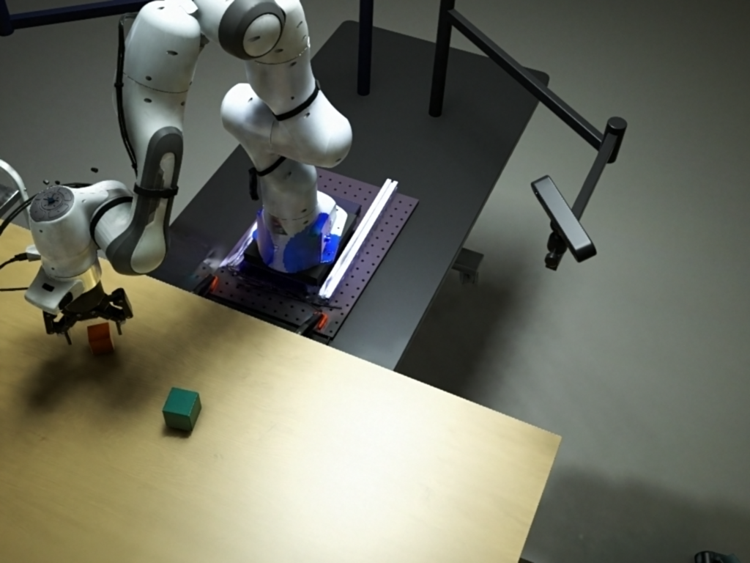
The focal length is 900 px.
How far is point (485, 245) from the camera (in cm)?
313.7
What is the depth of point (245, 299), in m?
1.862
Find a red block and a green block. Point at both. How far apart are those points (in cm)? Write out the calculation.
Red block: pixel (102, 341), depth ≈ 164.4 cm
Green block: pixel (188, 405), depth ≈ 154.4 cm
Difference in the image plane ≈ 20.7 cm
Depth difference = 164.4 − 154.4 = 10.0 cm
Distance = √(difference in the image plane² + depth difference²) = √(20.7² + 10.0²) = 23.0 cm
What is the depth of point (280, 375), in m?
1.652
